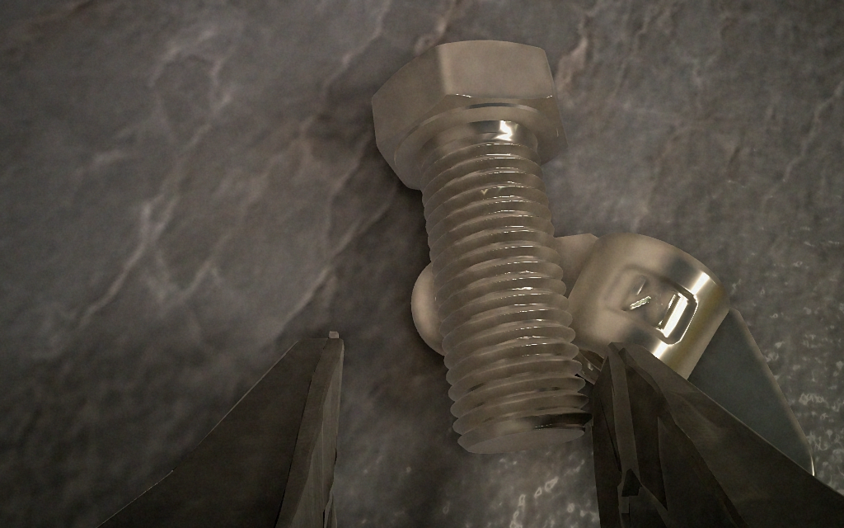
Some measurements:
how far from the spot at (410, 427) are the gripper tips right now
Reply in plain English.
Straight-line range from the fingertips to the spot at (410, 427): 1.8 centimetres.
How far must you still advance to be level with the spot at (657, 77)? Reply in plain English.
The forward distance from the fingertips along the approach axis to the spot at (657, 77) is 6.1 centimetres.
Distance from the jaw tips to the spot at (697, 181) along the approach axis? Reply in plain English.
The along-axis distance from the fingertips to the spot at (697, 181) works out to 4.7 centimetres.
